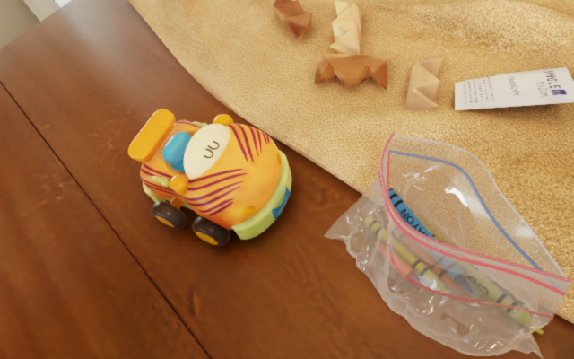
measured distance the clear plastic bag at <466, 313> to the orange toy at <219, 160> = 18.5 centimeters
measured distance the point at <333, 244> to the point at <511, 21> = 23.6 centimeters
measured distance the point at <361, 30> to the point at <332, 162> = 16.1 centimeters
